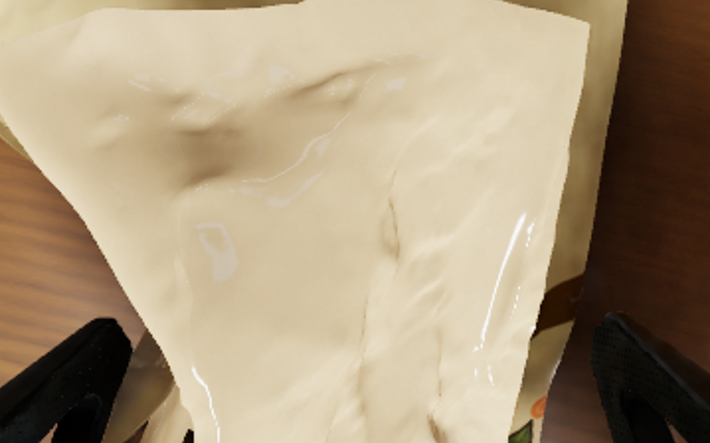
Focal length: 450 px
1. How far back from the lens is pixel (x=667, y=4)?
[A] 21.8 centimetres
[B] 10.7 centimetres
B
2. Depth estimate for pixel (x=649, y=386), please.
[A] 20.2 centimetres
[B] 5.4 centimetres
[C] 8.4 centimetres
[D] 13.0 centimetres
C
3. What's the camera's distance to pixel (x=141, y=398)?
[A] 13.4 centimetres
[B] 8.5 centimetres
B
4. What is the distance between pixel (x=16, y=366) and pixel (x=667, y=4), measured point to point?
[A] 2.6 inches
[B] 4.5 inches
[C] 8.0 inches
C
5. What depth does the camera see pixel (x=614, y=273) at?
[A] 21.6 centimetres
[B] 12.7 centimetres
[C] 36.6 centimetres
B
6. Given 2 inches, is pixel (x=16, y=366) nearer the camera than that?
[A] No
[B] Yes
A
